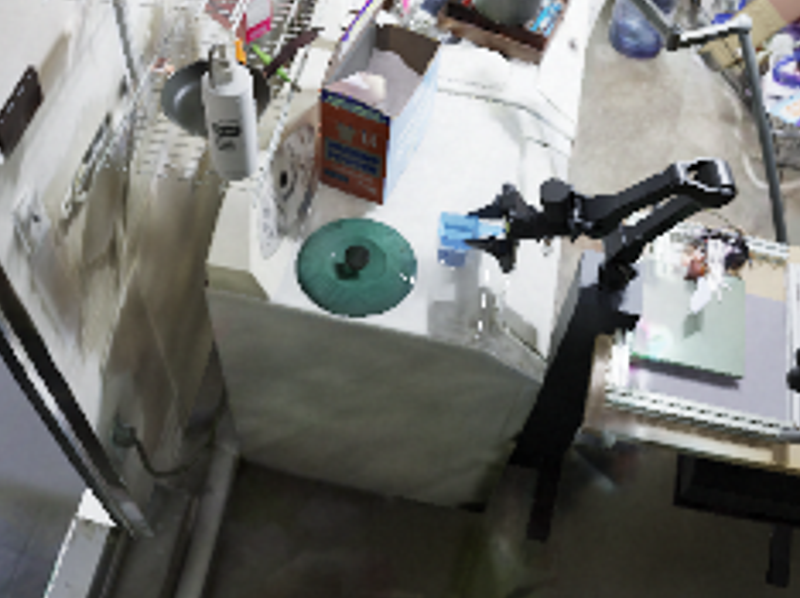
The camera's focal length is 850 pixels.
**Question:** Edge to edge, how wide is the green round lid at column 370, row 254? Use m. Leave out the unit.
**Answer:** 0.25

